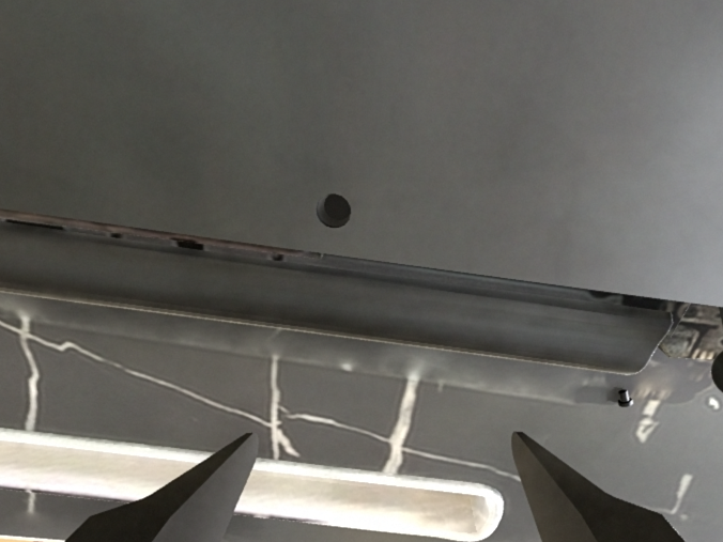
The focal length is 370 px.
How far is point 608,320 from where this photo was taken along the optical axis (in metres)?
0.08

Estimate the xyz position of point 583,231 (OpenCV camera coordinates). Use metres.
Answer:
(0.039, -0.007, 0.059)

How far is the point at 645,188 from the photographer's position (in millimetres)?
55

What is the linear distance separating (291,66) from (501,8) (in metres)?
0.03

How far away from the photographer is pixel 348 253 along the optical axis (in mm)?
66

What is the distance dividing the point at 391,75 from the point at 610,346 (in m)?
0.08

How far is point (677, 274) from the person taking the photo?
2.34 inches

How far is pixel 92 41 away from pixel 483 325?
0.290 feet

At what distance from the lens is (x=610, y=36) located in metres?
0.05

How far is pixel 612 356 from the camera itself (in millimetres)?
85

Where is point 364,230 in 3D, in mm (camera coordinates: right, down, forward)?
(1, -8, 64)

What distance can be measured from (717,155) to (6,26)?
111mm

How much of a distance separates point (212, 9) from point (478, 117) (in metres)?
0.04

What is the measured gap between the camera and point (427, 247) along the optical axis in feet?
0.21

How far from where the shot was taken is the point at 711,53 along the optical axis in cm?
4.7

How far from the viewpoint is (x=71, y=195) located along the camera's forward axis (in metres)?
0.07

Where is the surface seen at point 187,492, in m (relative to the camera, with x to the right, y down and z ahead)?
(-0.028, 0.036, 0.068)

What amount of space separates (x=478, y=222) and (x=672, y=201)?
0.03m
